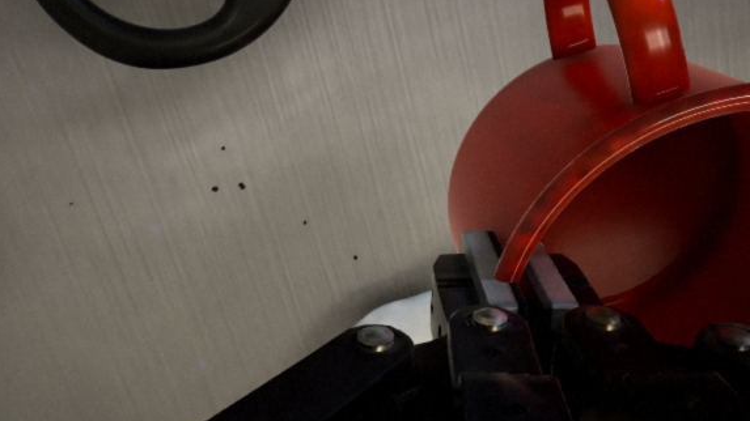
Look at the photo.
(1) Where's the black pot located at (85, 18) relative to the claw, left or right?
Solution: left
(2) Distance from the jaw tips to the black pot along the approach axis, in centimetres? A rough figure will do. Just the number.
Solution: 7
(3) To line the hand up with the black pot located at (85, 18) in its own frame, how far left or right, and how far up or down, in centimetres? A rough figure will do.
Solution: left: 10, then up: 4
